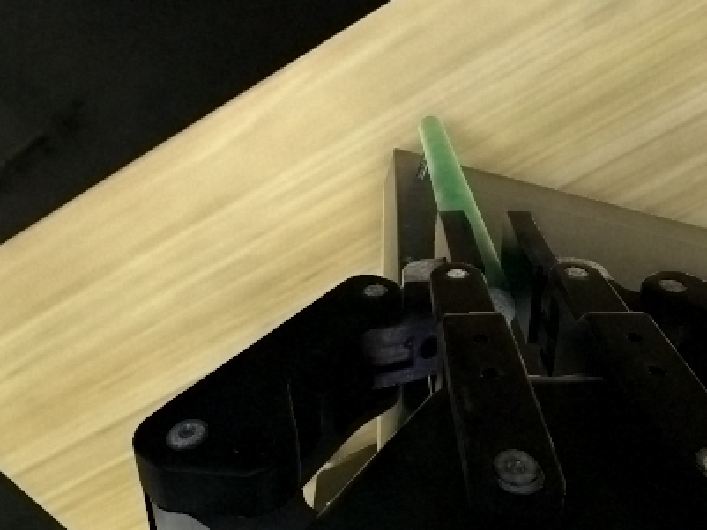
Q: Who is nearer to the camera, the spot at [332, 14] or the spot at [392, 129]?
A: spot at [392, 129]
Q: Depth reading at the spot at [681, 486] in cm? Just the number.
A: 6.9
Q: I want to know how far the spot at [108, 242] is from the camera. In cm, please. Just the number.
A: 42.0
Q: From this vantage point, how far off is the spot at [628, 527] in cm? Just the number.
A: 7.0
